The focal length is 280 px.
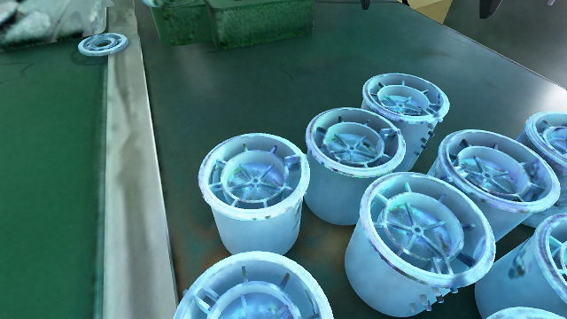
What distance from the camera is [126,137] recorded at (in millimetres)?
221

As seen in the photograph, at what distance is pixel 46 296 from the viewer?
0.15m

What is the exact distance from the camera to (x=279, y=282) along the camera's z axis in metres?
0.12

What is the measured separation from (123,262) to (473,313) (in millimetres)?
190

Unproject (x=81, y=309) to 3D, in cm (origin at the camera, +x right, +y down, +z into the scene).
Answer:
(-10.5, 7.8, 14.5)

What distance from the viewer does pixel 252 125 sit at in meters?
0.24

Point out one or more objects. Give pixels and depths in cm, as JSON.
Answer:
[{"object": "light blue cylinder", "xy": [452, 238], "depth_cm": 12.6}, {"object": "light blue ring", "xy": [85, 49], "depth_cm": 31.5}]

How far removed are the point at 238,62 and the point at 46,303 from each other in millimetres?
265

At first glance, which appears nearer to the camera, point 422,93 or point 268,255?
point 268,255

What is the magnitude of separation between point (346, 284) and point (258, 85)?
207 mm

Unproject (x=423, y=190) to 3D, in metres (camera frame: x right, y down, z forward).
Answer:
(0.071, 0.016, 0.141)

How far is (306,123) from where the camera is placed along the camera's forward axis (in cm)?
24.7

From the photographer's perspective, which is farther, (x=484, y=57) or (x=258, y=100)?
(x=484, y=57)

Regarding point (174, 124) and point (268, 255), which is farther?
point (174, 124)

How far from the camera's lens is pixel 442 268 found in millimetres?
110

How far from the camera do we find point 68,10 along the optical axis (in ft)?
1.07

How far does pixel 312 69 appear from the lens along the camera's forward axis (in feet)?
1.02

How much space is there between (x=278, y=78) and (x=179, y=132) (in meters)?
0.12
